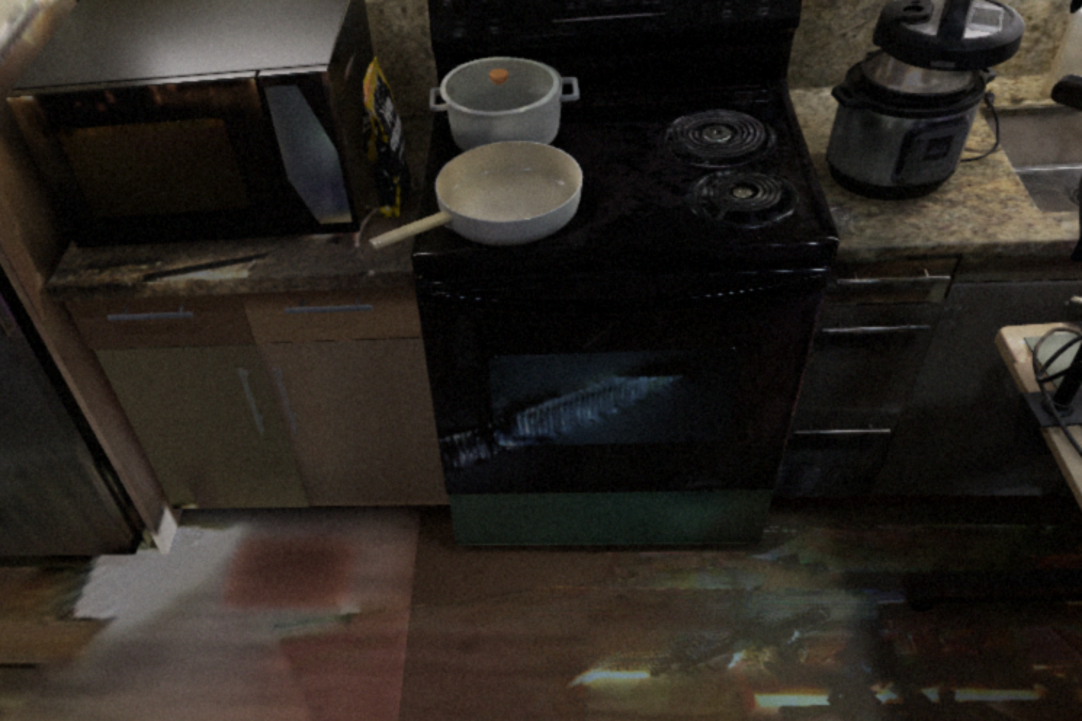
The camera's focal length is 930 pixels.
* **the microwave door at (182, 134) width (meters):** 0.48
